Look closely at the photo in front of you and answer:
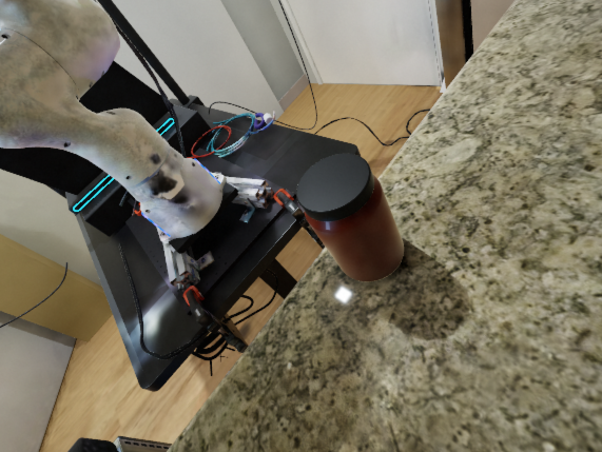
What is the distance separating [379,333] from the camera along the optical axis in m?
0.31

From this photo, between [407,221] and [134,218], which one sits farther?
[134,218]

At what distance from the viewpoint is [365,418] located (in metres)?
0.27

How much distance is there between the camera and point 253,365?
340 millimetres

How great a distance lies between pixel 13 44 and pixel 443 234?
544 mm

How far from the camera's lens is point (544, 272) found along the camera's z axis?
0.928 ft

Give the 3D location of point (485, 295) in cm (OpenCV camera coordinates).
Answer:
(15.6, 6.0, 29.0)

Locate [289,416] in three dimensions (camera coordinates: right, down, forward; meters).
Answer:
(-0.013, 0.176, 0.296)

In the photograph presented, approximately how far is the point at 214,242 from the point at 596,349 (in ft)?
1.84

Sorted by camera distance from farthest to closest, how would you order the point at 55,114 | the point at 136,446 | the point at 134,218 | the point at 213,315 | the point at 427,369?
the point at 134,218 → the point at 213,315 → the point at 55,114 → the point at 136,446 → the point at 427,369

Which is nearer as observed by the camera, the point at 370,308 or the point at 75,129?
the point at 370,308

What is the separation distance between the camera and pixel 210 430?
31.8cm

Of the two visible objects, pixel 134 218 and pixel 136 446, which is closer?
pixel 136 446

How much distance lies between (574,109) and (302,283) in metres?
0.34

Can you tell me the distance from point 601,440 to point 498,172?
235 millimetres

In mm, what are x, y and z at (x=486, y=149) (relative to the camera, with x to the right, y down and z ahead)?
(204, -87, 377)

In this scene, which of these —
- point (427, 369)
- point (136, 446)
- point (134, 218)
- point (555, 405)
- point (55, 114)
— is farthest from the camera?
point (134, 218)

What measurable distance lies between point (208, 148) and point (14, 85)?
570 millimetres

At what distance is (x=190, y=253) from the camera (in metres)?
0.64

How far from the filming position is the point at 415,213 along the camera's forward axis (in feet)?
1.20

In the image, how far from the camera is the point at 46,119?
38.6 cm

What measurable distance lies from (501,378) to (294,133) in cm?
64.2

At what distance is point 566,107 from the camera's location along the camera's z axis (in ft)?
1.20
